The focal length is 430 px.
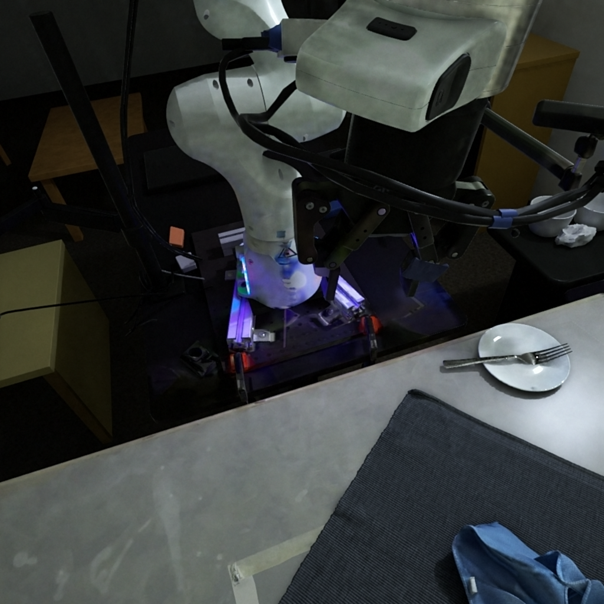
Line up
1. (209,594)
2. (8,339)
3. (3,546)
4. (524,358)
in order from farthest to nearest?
1. (8,339)
2. (524,358)
3. (3,546)
4. (209,594)

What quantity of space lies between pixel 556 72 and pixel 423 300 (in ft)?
4.614

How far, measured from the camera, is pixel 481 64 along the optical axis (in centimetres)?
19.5

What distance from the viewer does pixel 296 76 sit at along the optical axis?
0.642 ft

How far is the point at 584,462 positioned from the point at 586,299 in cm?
33.7

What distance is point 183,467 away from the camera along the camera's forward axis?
63.9 cm

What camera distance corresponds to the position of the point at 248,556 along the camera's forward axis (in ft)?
1.803

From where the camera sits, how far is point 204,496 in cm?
60.6

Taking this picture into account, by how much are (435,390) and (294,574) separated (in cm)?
33.9

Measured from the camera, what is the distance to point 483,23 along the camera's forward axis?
0.185 m

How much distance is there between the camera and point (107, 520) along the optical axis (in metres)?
0.594

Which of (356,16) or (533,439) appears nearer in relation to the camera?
(356,16)

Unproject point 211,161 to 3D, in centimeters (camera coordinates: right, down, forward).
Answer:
(-12.7, -19.7, 60.2)

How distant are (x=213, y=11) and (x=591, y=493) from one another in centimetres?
78.9

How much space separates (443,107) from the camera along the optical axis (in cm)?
19.2

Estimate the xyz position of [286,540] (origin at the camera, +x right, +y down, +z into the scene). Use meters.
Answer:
(-0.020, 0.310, 0.559)

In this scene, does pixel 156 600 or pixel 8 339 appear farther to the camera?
pixel 8 339
